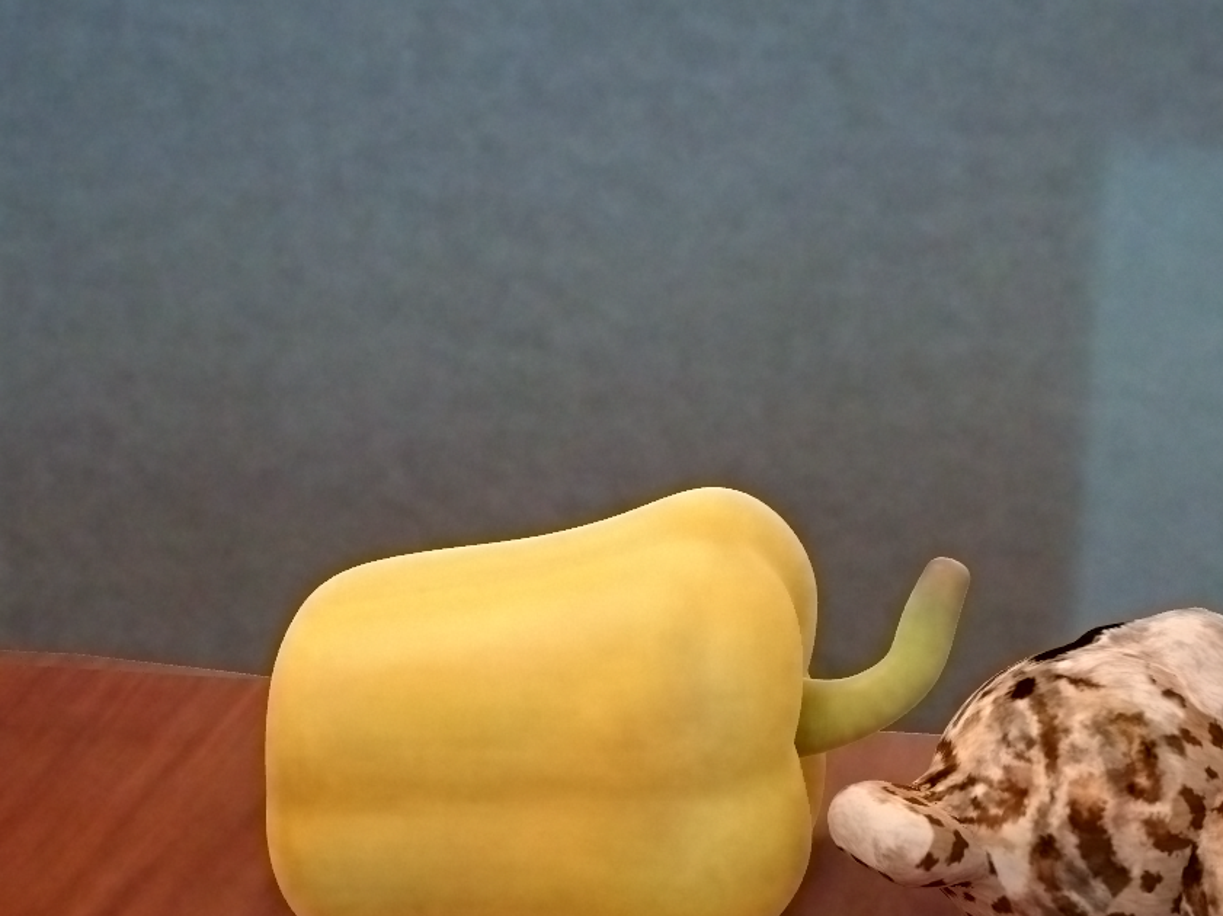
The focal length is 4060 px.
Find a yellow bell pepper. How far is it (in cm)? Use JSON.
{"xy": [681, 734], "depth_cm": 39.9}
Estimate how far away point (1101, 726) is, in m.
0.399
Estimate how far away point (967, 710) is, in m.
0.410
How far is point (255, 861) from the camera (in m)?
0.446
